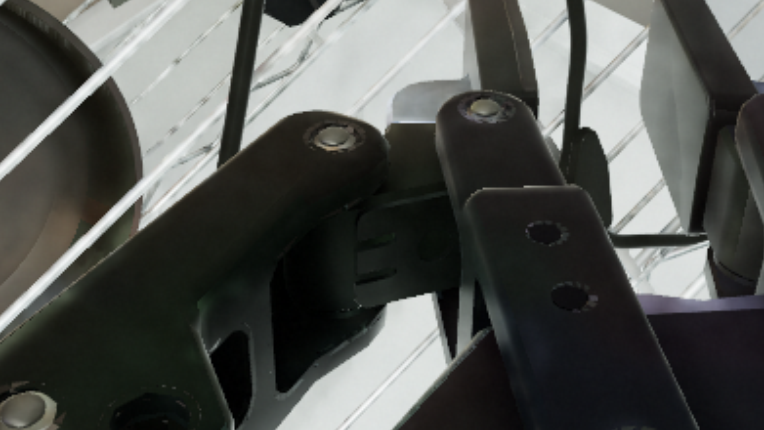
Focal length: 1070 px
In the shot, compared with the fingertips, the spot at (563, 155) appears lower.
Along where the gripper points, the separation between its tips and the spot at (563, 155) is 0.14 metres.
